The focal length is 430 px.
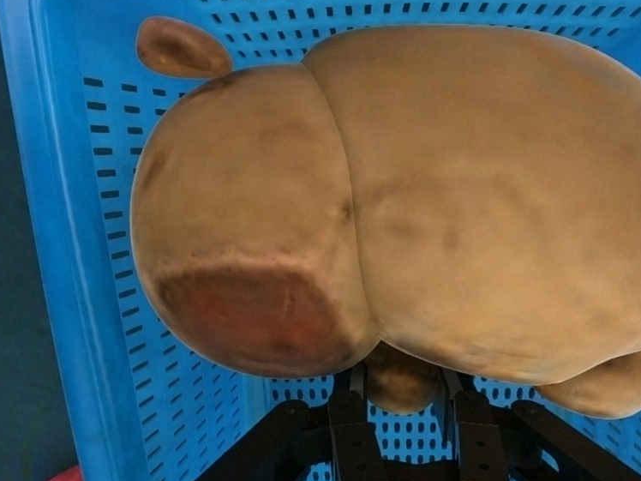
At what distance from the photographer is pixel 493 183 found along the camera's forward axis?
0.113 m

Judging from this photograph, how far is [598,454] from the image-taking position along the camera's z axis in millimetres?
116

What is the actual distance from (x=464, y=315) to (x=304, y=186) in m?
0.059

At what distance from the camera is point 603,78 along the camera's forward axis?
12.6 centimetres

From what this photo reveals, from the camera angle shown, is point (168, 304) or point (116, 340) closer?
point (168, 304)

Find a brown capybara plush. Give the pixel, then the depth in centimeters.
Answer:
(389,183), 12.2 centimeters

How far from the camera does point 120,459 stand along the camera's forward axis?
166mm

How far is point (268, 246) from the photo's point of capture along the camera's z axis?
12.3 centimetres

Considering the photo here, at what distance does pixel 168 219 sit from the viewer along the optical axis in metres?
0.130

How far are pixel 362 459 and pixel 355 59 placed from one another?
0.117 metres

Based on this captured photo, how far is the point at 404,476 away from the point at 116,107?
153mm

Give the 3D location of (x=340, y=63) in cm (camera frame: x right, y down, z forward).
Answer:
(0.7, -5.6, 13.8)

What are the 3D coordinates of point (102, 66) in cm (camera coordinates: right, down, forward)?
(-7.3, -5.8, 15.5)

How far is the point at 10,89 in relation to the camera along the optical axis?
0.142 meters

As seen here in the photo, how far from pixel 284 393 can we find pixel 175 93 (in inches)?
6.92

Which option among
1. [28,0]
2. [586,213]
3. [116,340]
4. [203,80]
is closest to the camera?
[586,213]

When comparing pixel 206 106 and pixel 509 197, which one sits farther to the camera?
pixel 206 106

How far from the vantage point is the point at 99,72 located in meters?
0.155
